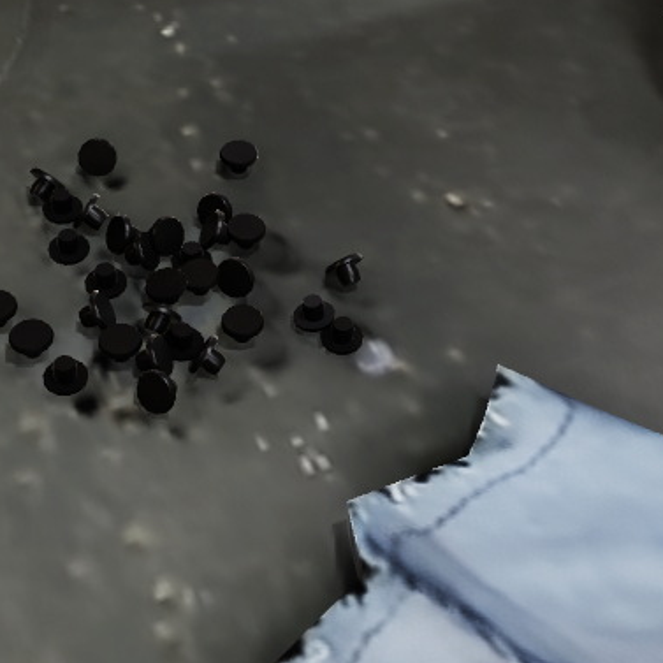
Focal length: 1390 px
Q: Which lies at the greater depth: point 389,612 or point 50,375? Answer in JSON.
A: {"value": "point 50,375"}
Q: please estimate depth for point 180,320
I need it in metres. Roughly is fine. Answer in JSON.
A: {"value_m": 0.37}
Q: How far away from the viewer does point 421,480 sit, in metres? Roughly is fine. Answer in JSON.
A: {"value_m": 0.33}
